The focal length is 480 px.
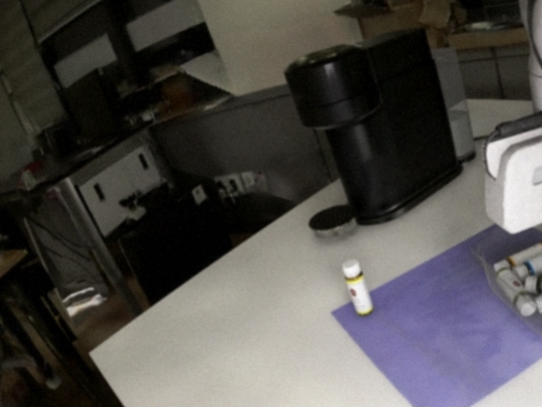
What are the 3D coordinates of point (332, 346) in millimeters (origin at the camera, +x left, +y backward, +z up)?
(-76, -583, -180)

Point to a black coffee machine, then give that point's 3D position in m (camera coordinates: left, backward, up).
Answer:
(392, 126), at (-0.203, -0.790, 0.133)

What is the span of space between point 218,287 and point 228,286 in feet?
0.07

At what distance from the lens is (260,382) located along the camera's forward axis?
0.57 metres

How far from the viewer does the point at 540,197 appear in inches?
13.53

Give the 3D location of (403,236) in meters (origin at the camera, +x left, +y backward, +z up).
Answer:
(-0.215, -0.759, -0.051)

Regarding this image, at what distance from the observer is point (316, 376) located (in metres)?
0.54

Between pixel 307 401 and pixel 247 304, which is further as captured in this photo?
pixel 247 304

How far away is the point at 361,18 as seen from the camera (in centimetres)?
186.3

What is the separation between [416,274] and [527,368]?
24.3 cm

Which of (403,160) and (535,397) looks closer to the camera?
(535,397)

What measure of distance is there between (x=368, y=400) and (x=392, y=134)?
1.535ft

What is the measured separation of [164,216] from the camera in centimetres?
208.9

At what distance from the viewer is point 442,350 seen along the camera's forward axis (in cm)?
50.0

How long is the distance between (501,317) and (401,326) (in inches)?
4.96

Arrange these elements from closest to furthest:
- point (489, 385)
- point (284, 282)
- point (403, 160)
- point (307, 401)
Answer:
point (489, 385)
point (307, 401)
point (284, 282)
point (403, 160)

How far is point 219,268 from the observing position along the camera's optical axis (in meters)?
0.89

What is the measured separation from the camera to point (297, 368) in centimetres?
56.9
